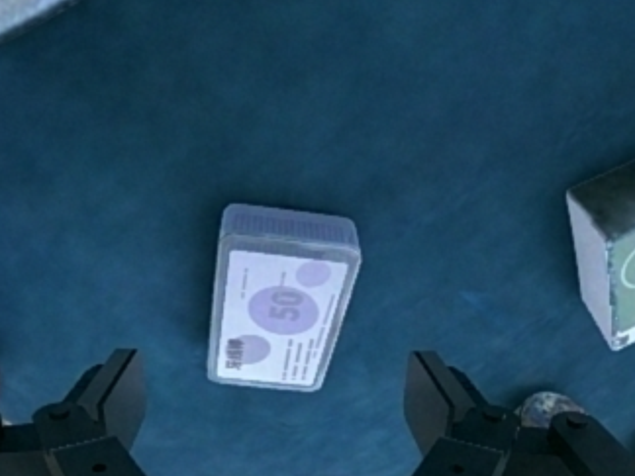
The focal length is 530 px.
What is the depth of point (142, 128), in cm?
20.0
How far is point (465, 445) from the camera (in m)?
0.085
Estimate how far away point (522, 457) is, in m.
0.098
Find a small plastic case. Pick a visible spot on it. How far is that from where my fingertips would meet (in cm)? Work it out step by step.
Where the fingertips would meet: at (275, 378), depth ≈ 15.1 cm
Small plastic case: at (300, 281), depth ≈ 21.7 cm
Forward = object depth − fingertip depth = 21.7 − 15.1 = 6.6 cm
Right of the fingertips ≈ 0.9 cm
Down from the fingertips ≈ -2.6 cm
Distance = √(forward² + right² + down²) = √(6.6² + 0.9² + (-2.6)²) = 7.2 cm
